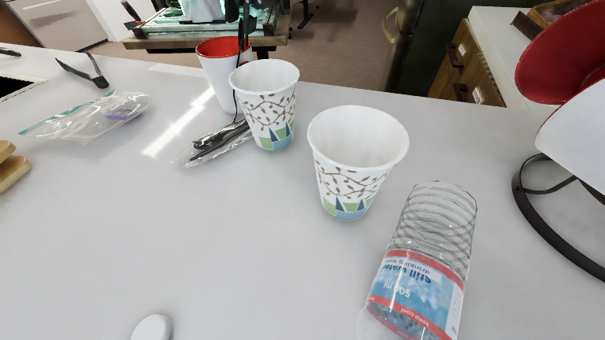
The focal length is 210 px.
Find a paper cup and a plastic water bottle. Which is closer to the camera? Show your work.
Paper cup: pixel (254, 81), depth ≈ 31.0 cm
Plastic water bottle: pixel (430, 238), depth ≈ 17.8 cm
Comparison: 17.8 < 31.0
Closer to the camera: plastic water bottle
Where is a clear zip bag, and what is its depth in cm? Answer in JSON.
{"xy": [78, 127], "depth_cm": 36.3}
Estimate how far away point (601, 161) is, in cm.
15.0
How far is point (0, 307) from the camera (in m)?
0.21
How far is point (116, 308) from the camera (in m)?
0.21
